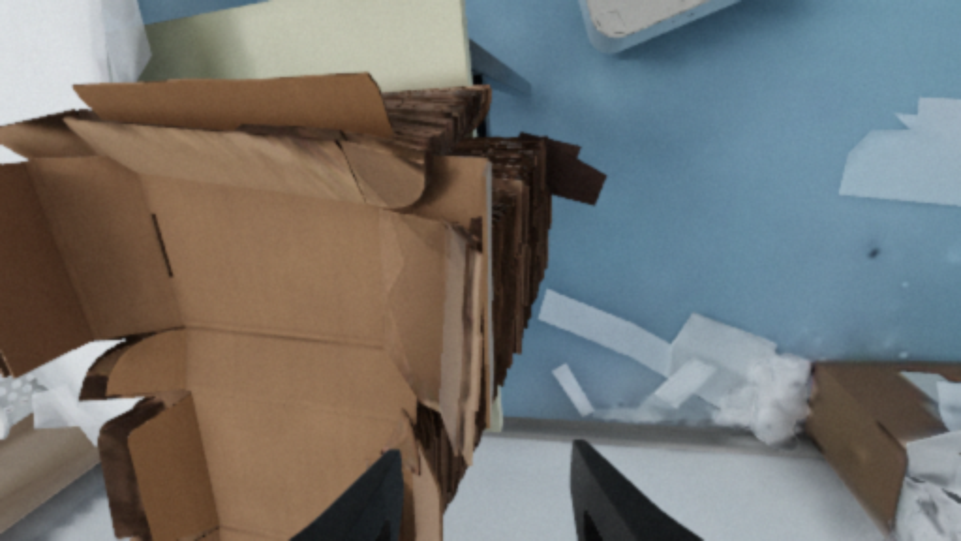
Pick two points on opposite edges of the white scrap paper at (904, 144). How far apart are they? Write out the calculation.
Real span ≈ 17.6 cm
Endpoints: (899, 200), (907, 114)
Span in pixels = √((907 - 899)² + (200 - 114)²) = 86 px
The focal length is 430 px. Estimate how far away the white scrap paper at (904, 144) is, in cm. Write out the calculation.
Distance = focal length · real span / span in pixels = 430 · 17.6 / 86 = 88.0 cm
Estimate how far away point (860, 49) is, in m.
0.861
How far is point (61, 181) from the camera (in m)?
0.212
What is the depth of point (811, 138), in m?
0.926
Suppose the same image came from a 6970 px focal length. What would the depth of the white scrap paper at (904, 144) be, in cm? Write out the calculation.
Distance = focal length · real span / span in pixels = 6970 · 17.6 / 86 = 1426.4 cm
